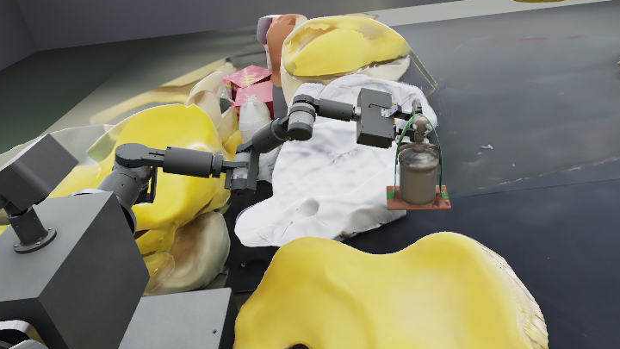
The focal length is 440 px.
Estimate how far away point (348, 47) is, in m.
1.766
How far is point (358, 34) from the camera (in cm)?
178.2
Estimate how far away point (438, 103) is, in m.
1.989
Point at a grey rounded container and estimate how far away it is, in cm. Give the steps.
Pixel: (417, 155)
Endpoints: (413, 101), (419, 210)
Size in pixels = √((419 - 413)² + (210 - 101)²) = 109 px
Physical size ≈ 27.4 cm
Distance from the camera = focal length · physical size / size in pixels = 440 · 27.4 / 109 = 110.6 cm
